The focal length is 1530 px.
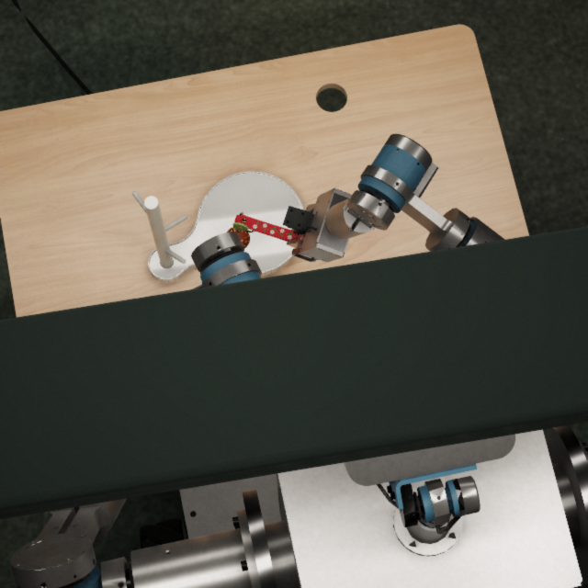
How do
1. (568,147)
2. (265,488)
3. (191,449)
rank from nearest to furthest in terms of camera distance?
(191,449) < (265,488) < (568,147)

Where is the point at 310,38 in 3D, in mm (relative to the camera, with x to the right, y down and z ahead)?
(33, -531, 3181)

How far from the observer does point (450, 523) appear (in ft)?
4.664

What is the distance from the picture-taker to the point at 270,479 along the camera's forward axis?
100.93 inches

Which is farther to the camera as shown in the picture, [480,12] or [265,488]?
[480,12]

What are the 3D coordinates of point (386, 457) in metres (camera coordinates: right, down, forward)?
(0.083, 0.147, 1.370)

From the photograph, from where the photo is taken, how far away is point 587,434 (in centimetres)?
292.7

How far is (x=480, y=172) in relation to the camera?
2.396 m

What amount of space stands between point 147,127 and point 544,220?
0.978 meters

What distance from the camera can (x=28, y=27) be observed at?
10.444ft

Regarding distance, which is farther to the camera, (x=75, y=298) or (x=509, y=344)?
(x=75, y=298)

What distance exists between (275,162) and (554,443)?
92.1 centimetres

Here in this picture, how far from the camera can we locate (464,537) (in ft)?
4.946

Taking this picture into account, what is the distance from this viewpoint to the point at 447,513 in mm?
1386

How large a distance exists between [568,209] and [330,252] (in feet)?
4.012

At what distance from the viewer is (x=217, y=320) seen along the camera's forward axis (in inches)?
34.07

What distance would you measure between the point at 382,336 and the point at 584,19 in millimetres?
2476
